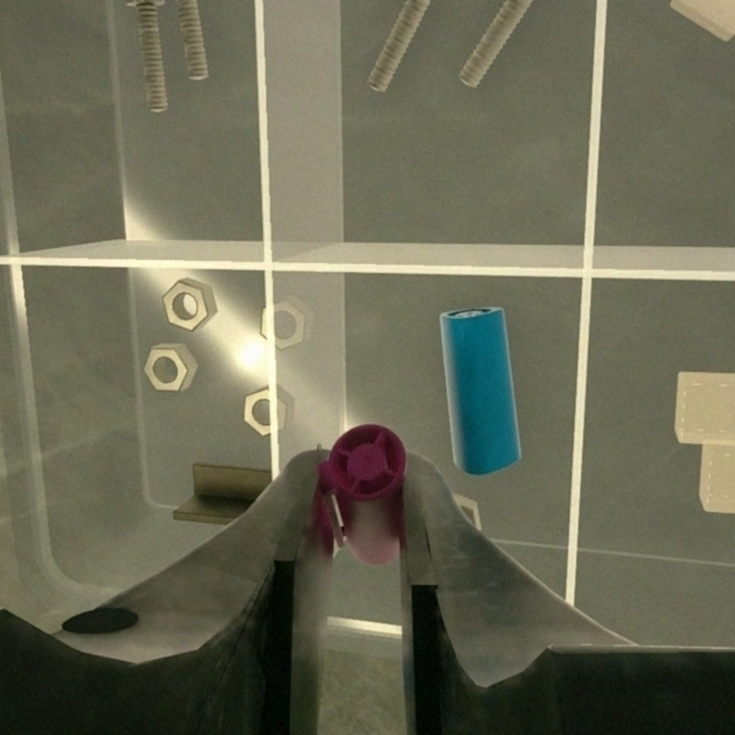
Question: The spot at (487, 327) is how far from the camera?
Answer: Somewhere near 15.0 cm.

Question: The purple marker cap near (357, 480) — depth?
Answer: Roughly 12.1 cm from the viewpoint.

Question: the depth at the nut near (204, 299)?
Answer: About 16.8 cm.

